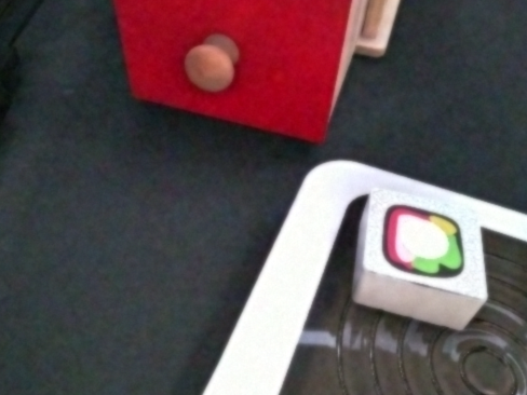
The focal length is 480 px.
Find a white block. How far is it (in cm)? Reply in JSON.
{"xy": [405, 244], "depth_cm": 15.6}
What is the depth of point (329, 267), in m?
0.173
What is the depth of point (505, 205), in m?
0.235
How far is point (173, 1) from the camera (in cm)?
22.3
